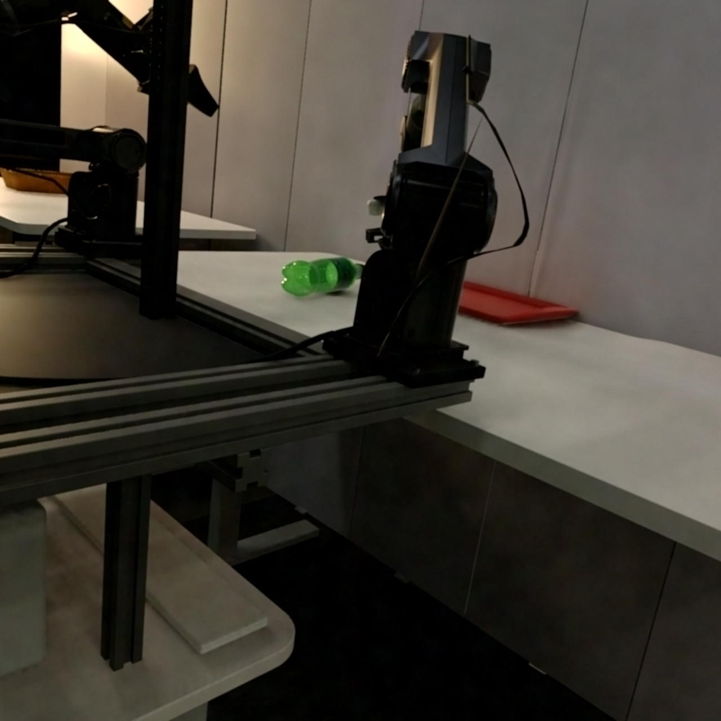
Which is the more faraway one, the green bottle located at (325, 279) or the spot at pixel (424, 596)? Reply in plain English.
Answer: The spot at pixel (424, 596) sits farther back.
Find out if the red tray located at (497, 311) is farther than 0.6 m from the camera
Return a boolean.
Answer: true
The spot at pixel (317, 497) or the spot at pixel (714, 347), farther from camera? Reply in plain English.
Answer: The spot at pixel (317, 497) lies farther out.
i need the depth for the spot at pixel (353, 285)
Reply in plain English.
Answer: Maybe 1.42 m.
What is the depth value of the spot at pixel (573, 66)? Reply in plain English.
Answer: Maybe 1.34 m.
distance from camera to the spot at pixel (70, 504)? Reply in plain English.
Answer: I'd say 0.96 m.
